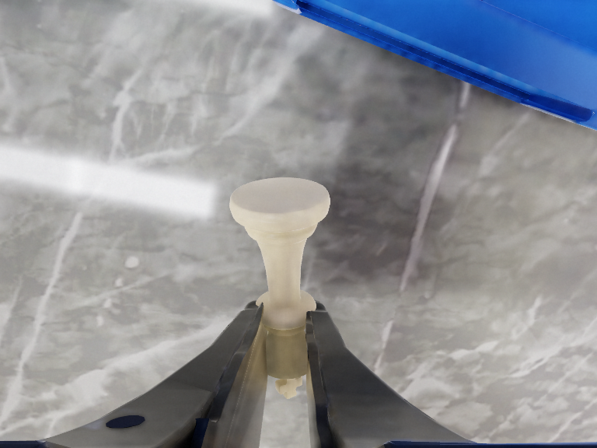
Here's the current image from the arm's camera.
depth to the point at (x=381, y=421) (mm)	71
the point at (x=542, y=10) distance to camera (mm)	151
the point at (x=491, y=425) rearward offset from the point at (x=148, y=93) (mm)	54
closer one (the point at (x=162, y=369), the point at (x=392, y=106))	point at (x=392, y=106)
estimated depth of the point at (x=310, y=96) (mm)	162
measured distance the point at (x=542, y=10) to the point at (x=381, y=421) (mm)	138
